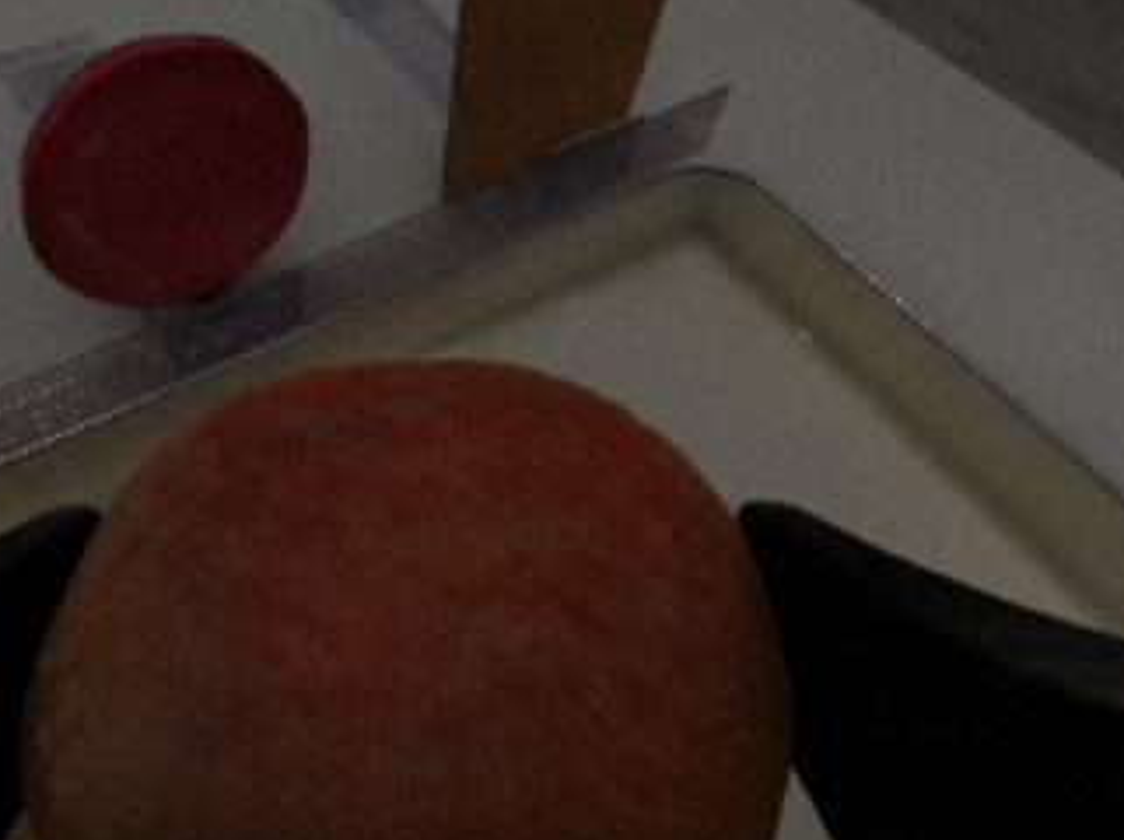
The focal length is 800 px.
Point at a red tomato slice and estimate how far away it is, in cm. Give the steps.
Position in the image: (141, 131)
Endpoints: (54, 276), (265, 65)
Span in the image = sqrt((265 - 54)**2 + (276 - 65)**2) = 298 px
Physical span ~ 7.7 cm
Distance = focal length * physical span / span in the image = 800 * 7.7 / 298 = 20.7 cm
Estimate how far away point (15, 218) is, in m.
0.268
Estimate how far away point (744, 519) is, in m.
0.109
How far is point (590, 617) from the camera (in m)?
0.085
